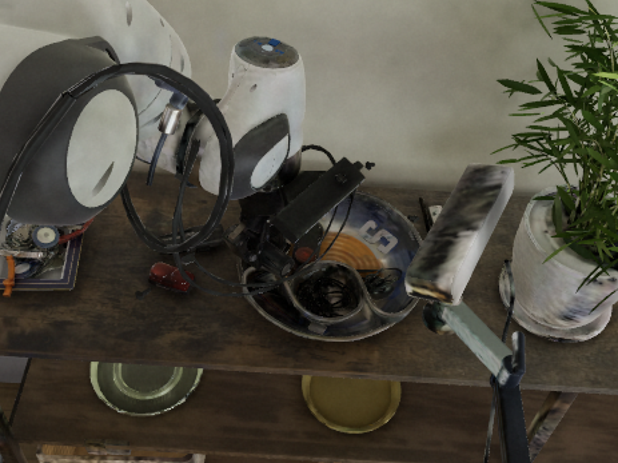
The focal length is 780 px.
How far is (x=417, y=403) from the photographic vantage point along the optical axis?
4.717 ft

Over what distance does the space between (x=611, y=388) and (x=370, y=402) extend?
457 millimetres

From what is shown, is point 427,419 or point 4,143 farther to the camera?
point 427,419

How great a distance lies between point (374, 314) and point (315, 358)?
10.3cm

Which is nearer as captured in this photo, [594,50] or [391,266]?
[594,50]

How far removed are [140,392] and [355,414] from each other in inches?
15.20

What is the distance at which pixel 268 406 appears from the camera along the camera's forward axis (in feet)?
4.639

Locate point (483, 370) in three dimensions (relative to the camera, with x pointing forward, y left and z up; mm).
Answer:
(1104, -244, -194)

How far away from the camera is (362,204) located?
4.092 feet

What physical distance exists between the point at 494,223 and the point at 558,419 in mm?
604

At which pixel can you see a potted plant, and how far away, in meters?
[575, 260], 1.039 meters

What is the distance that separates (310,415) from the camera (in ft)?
4.618

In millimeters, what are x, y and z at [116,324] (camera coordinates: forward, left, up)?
(1111, 273, -133)

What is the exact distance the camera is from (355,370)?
1.091 meters

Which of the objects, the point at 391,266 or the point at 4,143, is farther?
the point at 391,266

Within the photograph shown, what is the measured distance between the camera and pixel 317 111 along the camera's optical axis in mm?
1214

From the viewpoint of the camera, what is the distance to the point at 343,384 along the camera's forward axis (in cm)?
144.3

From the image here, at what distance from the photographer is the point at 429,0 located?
3.477 ft
